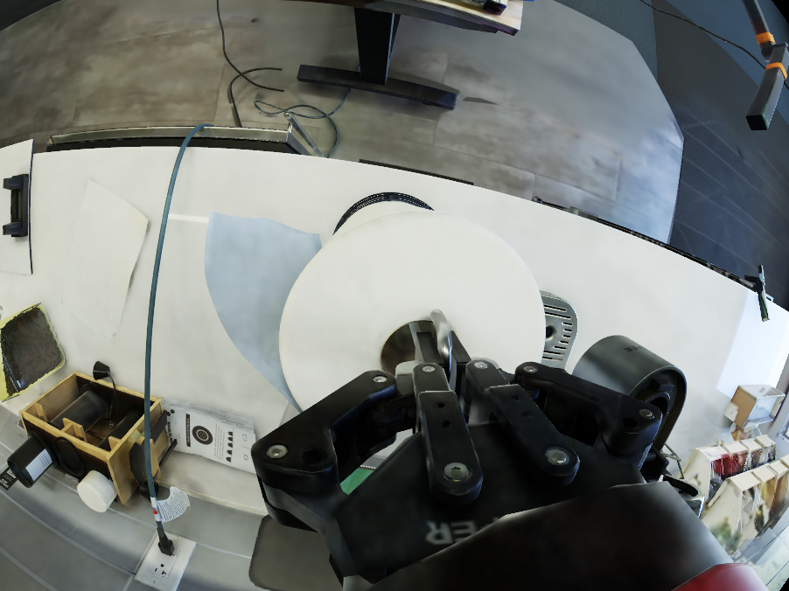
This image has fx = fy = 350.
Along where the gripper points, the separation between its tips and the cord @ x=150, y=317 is 23.9 centimeters.
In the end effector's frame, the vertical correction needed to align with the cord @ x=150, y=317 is 7.1 centimeters down.
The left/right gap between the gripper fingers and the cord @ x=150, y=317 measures 34.0 centimeters to the left.
